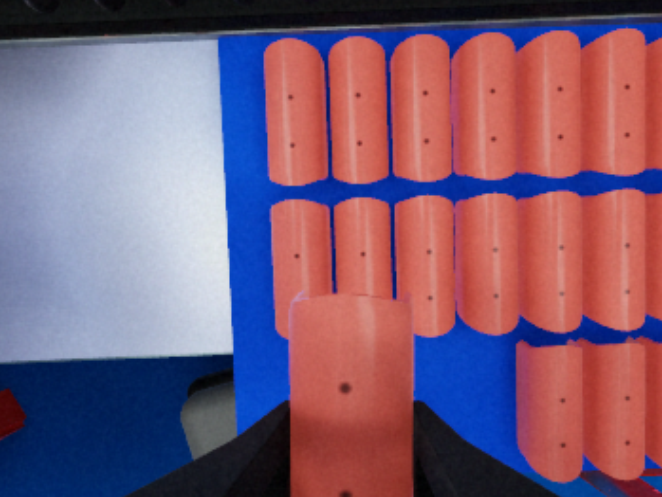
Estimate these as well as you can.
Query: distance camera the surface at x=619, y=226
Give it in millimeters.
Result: 273 millimeters
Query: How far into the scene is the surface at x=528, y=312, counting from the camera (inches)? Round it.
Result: 11 inches
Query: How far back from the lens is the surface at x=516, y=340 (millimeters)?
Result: 315 millimeters
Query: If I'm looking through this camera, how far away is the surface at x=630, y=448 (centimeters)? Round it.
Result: 28 centimeters
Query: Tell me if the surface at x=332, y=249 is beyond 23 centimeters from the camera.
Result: yes
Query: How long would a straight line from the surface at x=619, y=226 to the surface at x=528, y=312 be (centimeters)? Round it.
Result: 7 centimeters
